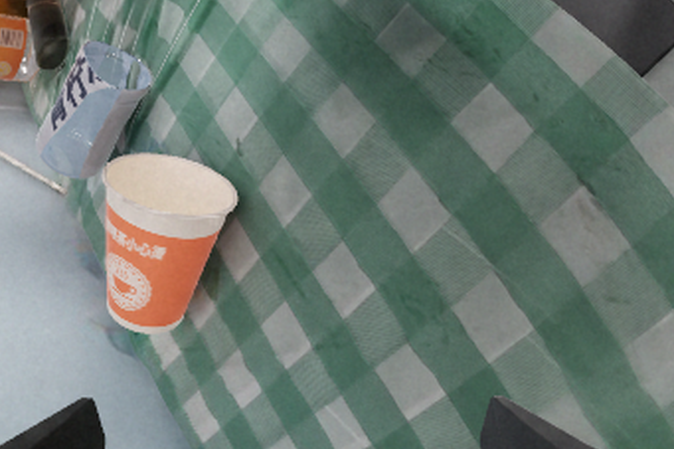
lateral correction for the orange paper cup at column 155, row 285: left
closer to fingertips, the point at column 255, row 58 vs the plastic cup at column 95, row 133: the point at column 255, row 58
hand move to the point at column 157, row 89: left 115 mm, up 35 mm, forward 355 mm
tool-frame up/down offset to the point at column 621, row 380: down 58 mm
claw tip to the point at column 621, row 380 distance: 182 mm
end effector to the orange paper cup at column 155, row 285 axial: 216 mm
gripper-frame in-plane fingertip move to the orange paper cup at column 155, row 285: left 92 mm, down 79 mm
